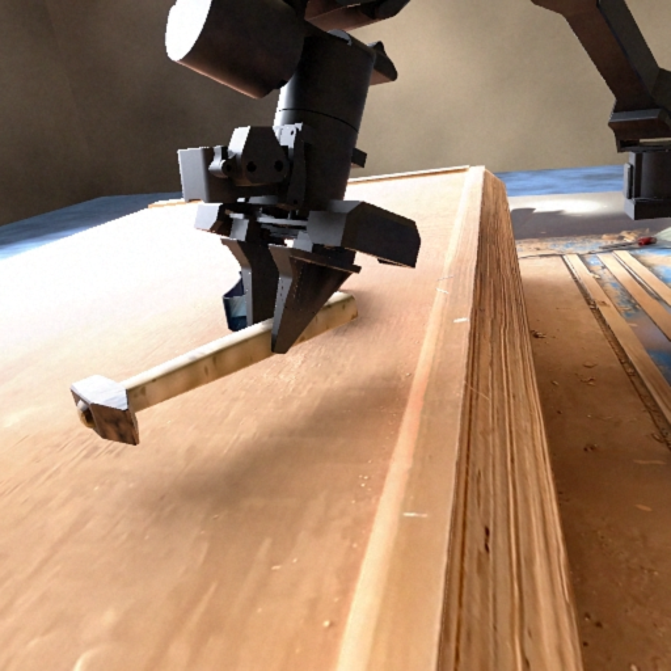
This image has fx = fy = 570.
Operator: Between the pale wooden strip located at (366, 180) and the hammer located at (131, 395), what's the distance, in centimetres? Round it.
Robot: 117
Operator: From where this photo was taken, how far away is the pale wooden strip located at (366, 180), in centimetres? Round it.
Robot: 140
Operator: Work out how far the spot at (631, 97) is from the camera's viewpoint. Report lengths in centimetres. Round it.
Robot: 64
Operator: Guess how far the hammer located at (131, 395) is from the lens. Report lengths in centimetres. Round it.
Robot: 33
